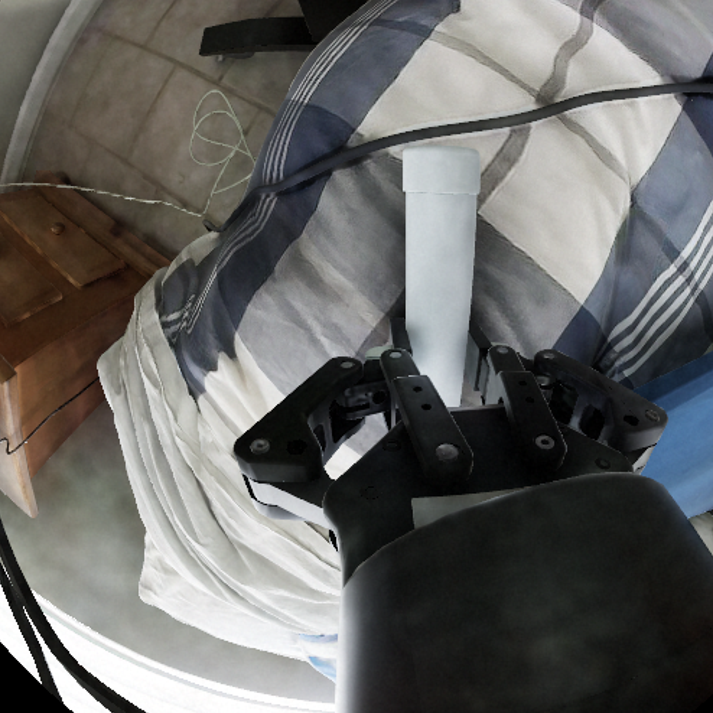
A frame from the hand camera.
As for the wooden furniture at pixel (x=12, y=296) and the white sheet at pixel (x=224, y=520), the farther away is the wooden furniture.
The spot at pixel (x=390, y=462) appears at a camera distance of 8.2 cm.
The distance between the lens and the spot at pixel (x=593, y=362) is 19.1 cm.
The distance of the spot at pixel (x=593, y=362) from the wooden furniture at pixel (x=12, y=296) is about 79.3 cm.
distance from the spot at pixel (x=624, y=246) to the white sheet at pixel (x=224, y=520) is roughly 35.6 cm
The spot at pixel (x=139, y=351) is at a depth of 26.0 cm.
